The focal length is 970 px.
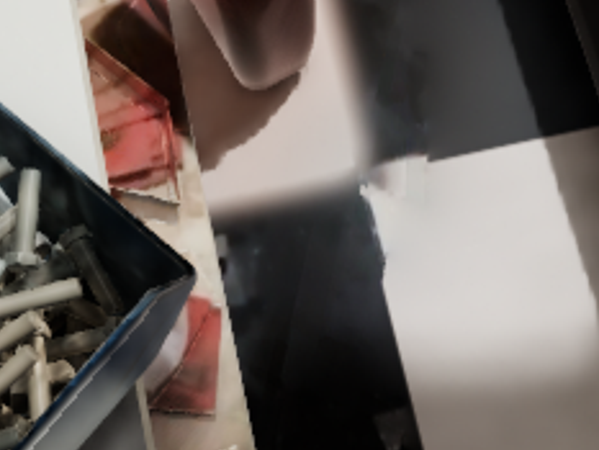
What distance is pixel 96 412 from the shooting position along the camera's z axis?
304 millimetres

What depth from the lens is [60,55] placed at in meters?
0.354

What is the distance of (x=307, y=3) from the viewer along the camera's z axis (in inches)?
33.68

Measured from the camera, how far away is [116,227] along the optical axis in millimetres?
311

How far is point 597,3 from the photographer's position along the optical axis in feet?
2.933

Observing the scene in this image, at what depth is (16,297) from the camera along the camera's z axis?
0.284m
